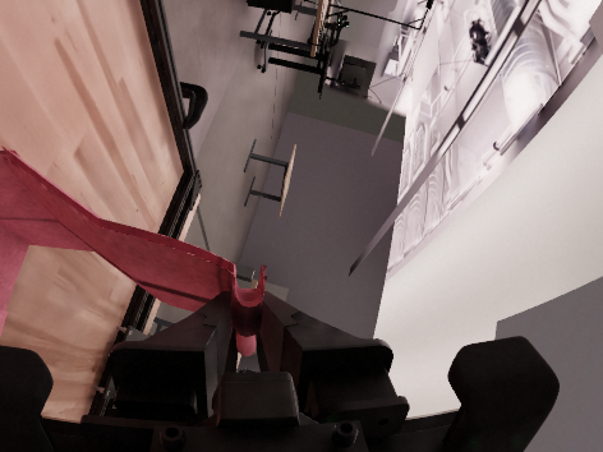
the point at (1, 446) range from camera: 7.3cm.
camera depth of the point at (316, 353): 11.1cm.
estimated depth of the point at (124, 110): 42.6cm.
